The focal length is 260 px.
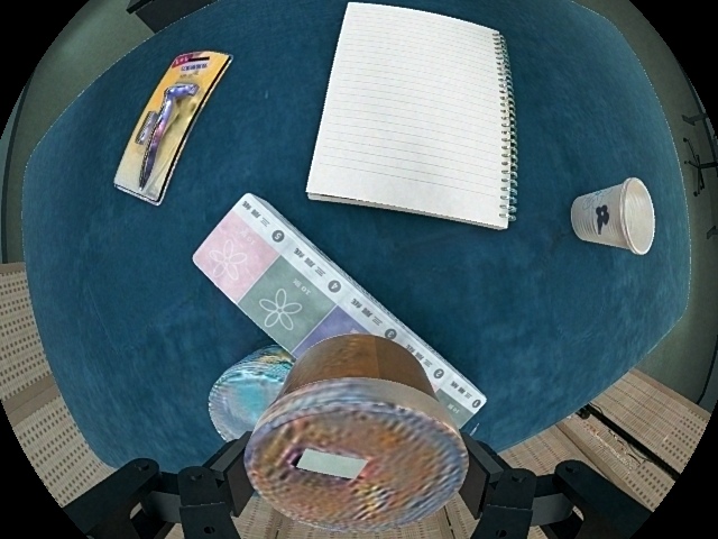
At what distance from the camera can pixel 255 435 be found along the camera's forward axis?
68 millimetres

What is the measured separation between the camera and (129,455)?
24.4cm

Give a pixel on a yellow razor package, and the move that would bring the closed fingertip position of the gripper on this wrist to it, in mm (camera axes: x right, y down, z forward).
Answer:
[146,177], offset (-224, -178, 104)

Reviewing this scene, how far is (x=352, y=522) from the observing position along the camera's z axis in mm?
75

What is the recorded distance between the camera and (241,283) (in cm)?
17.6

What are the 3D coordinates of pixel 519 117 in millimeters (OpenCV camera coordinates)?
(173, -163, 212)

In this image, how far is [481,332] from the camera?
0.231m

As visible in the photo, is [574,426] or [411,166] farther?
[574,426]

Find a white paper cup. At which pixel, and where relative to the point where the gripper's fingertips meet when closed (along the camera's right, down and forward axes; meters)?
[594, 216], offset (0.234, -0.134, 0.086)

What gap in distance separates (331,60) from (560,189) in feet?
0.909

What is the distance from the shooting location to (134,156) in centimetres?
20.2

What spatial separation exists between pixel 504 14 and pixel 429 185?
0.312 meters

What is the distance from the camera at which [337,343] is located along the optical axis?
0.117 metres

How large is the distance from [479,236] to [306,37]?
0.275m

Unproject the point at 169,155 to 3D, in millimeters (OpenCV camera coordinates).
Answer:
(-194, -117, 204)

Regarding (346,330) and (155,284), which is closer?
(346,330)

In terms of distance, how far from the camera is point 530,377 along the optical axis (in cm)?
23.7

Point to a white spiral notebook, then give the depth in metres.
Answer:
(393, 97), 0.202 metres

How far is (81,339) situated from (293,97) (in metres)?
0.446

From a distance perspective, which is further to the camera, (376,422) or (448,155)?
(448,155)
